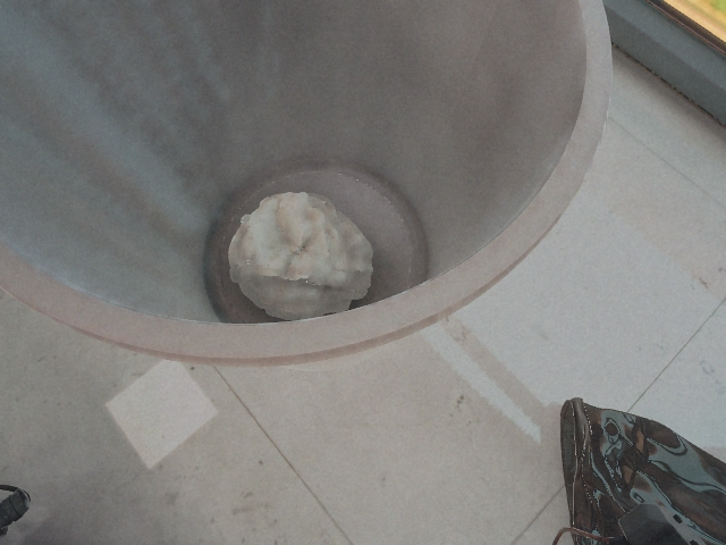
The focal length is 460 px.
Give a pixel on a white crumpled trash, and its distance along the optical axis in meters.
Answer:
[279,260], 0.270 meters

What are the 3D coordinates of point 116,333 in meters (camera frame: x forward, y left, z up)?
(0.115, 0.062, -0.015)

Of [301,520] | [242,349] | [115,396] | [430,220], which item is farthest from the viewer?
[115,396]

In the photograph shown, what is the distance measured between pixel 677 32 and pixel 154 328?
1.054 metres

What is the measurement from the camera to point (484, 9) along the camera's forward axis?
0.687ft

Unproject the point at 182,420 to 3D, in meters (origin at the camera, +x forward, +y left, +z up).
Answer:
(0.630, 0.250, -0.204)

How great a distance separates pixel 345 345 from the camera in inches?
4.58

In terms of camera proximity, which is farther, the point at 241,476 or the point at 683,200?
the point at 683,200

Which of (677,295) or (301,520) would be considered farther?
(677,295)

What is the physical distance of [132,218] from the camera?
0.843 feet

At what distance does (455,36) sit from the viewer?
0.772 ft

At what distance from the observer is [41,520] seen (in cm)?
58.4

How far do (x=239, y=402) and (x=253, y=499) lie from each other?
12.5 centimetres

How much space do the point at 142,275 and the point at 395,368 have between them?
0.476 m

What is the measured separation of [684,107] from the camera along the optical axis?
84.9 cm

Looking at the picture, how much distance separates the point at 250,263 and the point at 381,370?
425mm

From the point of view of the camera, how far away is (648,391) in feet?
2.167

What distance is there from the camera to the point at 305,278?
276 millimetres
